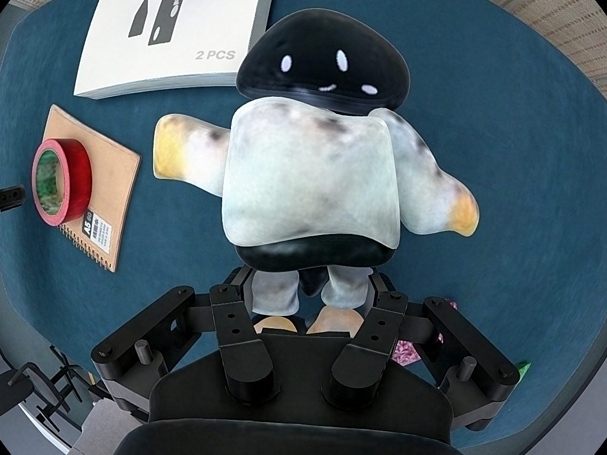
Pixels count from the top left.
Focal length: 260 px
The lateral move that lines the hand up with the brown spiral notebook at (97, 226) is 25 centimeters left.
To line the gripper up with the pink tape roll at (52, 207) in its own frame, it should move 33 centimeters left and 4 centimeters up.
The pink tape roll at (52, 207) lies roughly 33 centimeters from the fingertips.
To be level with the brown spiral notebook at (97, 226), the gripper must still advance 8 centimeters.
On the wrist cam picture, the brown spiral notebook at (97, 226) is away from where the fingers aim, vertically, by 1 centimeter up.
